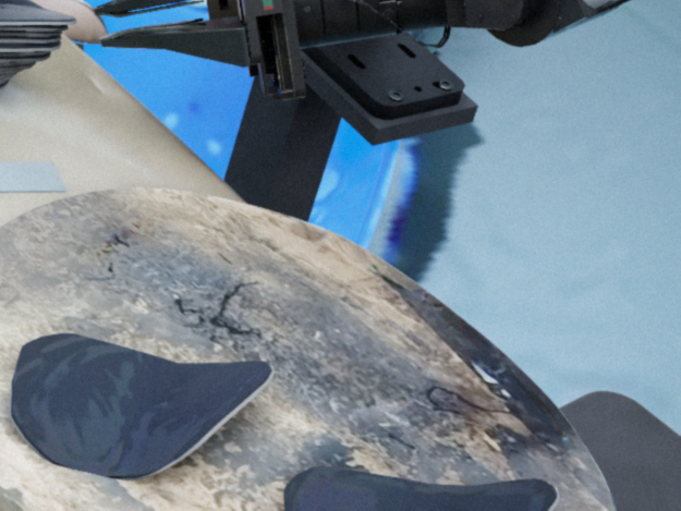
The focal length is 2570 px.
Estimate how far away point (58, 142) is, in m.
1.393
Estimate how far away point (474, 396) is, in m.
1.276
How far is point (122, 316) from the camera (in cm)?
126.1
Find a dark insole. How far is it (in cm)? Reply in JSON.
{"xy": [140, 420], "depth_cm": 119.3}
